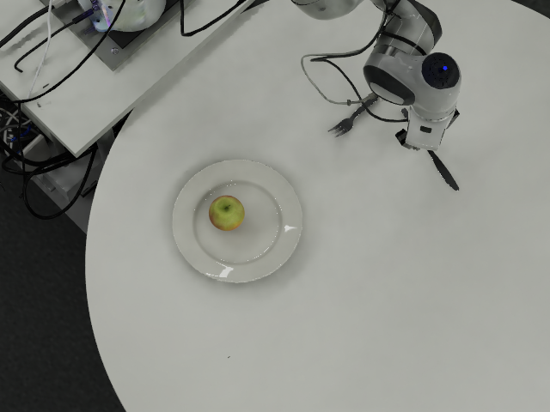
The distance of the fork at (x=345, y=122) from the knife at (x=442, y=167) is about 0.2m.
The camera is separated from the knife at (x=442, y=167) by 3.3m.
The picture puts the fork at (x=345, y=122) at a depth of 3.3m.
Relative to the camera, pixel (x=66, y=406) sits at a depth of 3.9m.
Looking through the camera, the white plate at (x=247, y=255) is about 3.2m away.
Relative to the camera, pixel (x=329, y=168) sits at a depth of 3.3m.
